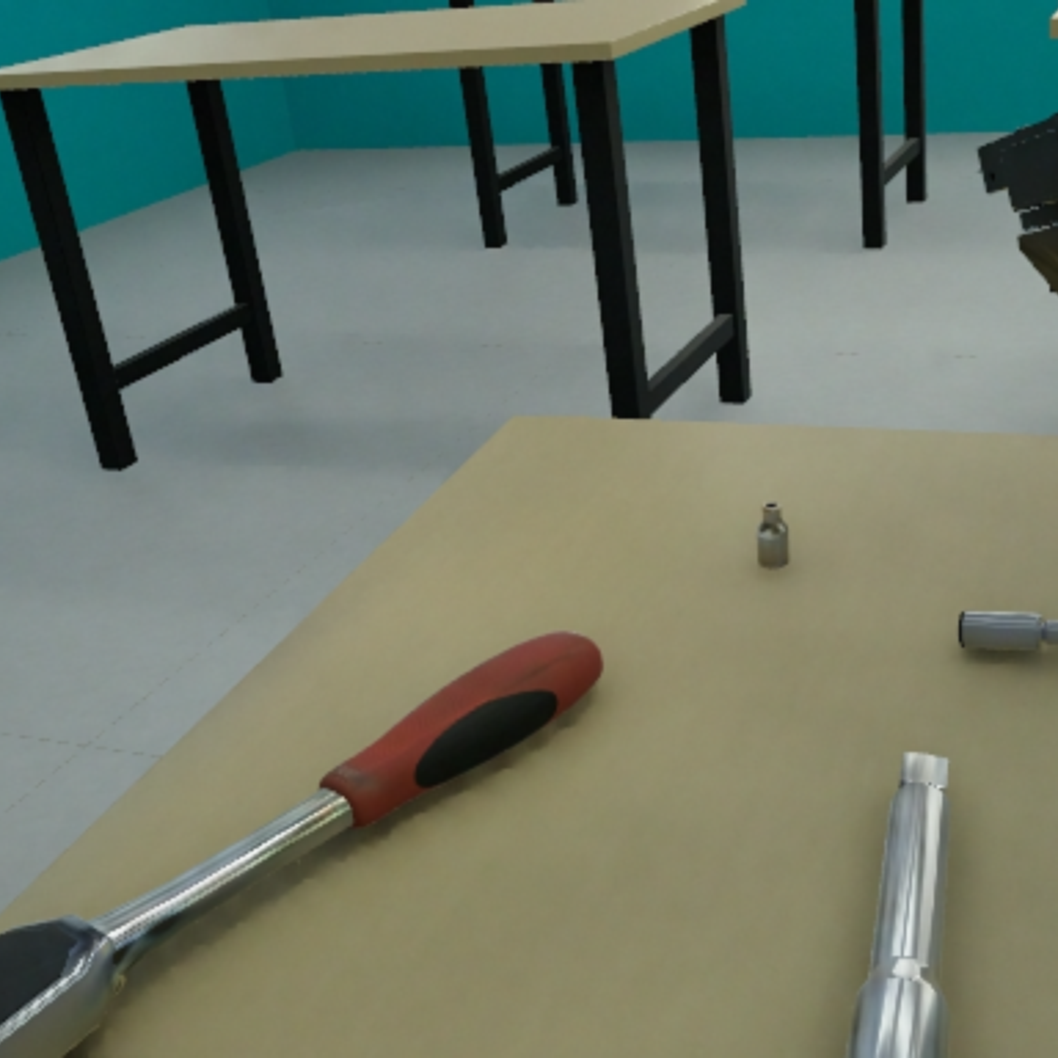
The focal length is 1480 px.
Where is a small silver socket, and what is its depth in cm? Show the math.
Pixel: (770, 555)
Edges: (774, 501), (774, 570)
Size in the image = 570 − 501 = 69 px
Real size ≈ 2.6 cm
Distance from the camera = focal length × real size ÷ size in the image = 1480 × 2.6 ÷ 69 = 55.8 cm
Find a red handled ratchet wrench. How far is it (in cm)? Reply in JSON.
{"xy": [48, 1009], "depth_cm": 33.6}
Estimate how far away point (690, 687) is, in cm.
47.3
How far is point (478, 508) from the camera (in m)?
0.62
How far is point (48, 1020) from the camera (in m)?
0.34
